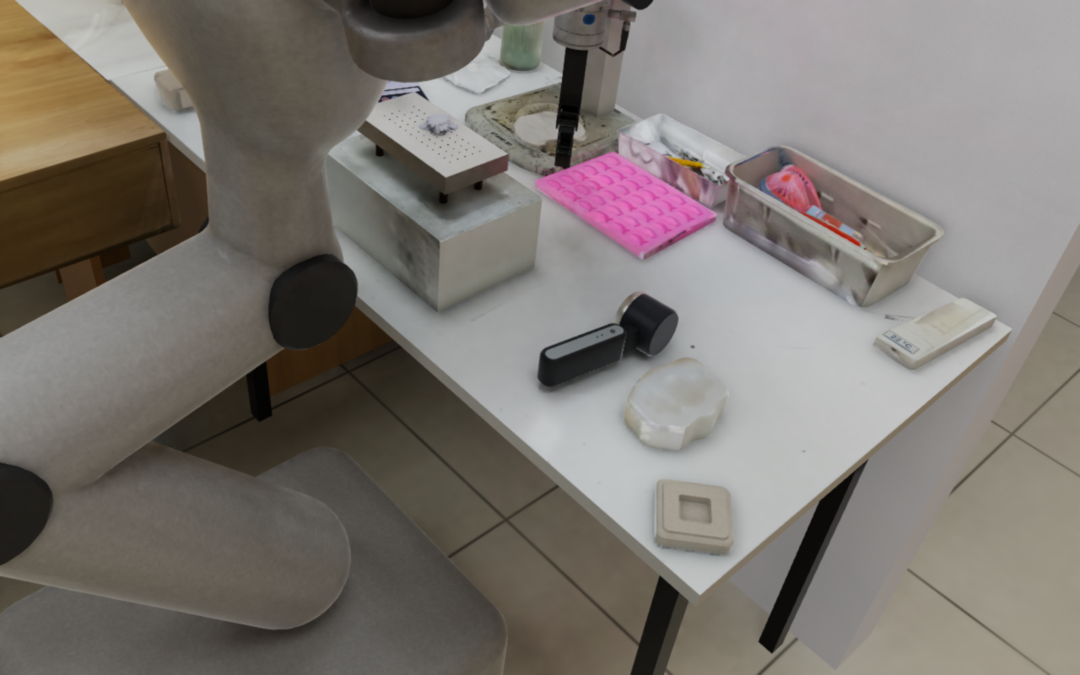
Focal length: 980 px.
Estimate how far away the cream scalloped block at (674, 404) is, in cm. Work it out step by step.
True size ≈ 8.8 cm
Opposite edges: (644, 373), (706, 436)
Size in the image = √((706 − 644)² + (436 − 373)²) = 88 px
Distance = focal length × true size ÷ size in the image = 980 × 8.8 ÷ 88 = 98.0 cm
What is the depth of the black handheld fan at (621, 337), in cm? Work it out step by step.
True size ≈ 16.3 cm
Opposite edges: (545, 385), (670, 308)
Size in the image = √((670 − 545)² + (385 − 308)²) = 147 px
Distance = focal length × true size ÷ size in the image = 980 × 16.3 ÷ 147 = 108.7 cm
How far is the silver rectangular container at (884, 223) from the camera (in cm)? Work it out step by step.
True size ≈ 25.7 cm
Opposite edges: (726, 175), (913, 274)
Size in the image = √((913 − 726)² + (274 − 175)²) = 212 px
Distance = focal length × true size ÷ size in the image = 980 × 25.7 ÷ 212 = 118.8 cm
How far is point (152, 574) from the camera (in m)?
1.013
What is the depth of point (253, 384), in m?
1.915
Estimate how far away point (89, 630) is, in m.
1.301
